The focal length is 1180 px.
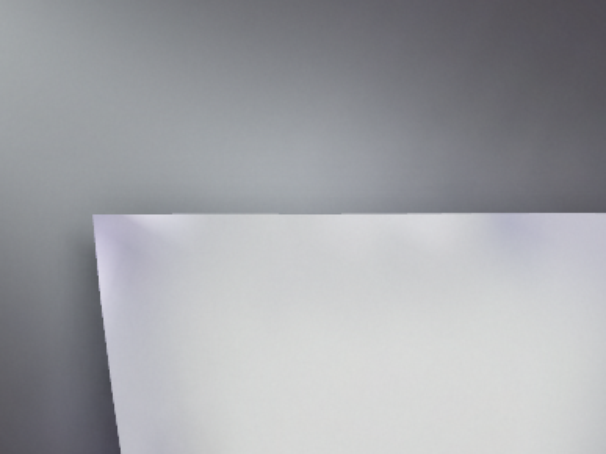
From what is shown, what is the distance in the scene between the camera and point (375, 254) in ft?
0.341

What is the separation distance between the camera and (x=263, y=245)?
4.15 inches

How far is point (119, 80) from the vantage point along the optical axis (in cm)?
12.4

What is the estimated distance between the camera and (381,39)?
0.404 feet

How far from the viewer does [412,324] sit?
0.327 ft

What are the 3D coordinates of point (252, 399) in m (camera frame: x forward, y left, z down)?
(0.096, 0.004, 0.014)

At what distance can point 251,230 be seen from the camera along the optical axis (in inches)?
4.19

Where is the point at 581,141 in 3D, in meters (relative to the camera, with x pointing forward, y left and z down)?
(0.118, -0.028, -0.009)

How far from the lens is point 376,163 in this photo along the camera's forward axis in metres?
0.119

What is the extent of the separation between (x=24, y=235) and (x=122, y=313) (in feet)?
0.068

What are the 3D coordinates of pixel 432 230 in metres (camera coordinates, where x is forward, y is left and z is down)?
(0.105, -0.012, 0.000)

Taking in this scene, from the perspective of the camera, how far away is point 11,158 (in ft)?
0.400

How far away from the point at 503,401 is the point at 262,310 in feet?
0.071

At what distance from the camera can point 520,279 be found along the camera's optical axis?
102 millimetres
